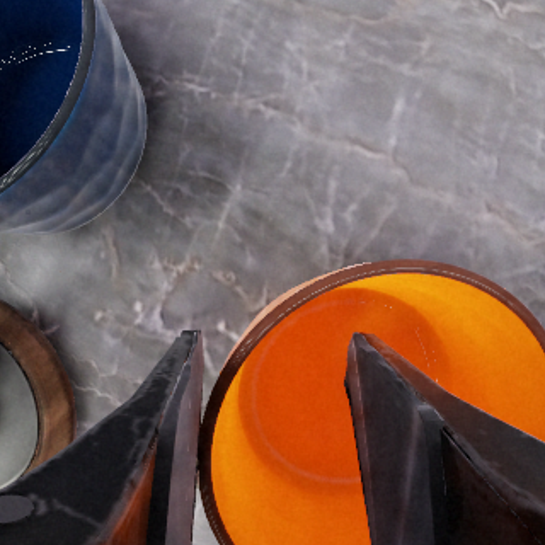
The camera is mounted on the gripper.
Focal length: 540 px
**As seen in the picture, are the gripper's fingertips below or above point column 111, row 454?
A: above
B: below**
A

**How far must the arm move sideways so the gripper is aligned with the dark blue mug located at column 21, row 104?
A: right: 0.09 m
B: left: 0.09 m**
B

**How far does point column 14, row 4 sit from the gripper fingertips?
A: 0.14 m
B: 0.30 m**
A

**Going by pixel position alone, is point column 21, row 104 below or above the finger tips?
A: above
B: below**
A

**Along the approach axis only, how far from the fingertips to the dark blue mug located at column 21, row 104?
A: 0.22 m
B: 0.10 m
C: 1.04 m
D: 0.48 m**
B

